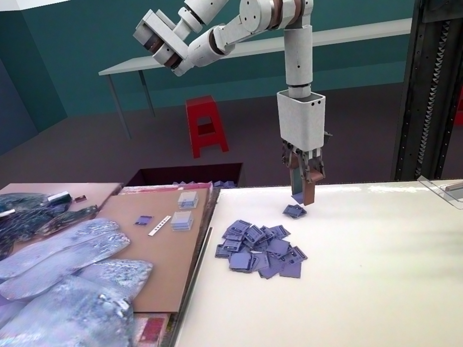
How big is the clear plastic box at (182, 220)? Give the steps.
Real span ≈ 4.6 cm
Edges: (170, 222), (193, 220)
Span in pixels = sqrt((193 - 170)^2 + (222 - 220)^2) = 23 px
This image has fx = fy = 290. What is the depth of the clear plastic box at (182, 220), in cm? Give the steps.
Depth = focal length * real span / span in pixels = 290 * 4.6 / 23 = 58.0 cm
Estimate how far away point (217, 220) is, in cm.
60.7
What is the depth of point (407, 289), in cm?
40.9
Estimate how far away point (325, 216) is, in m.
0.567
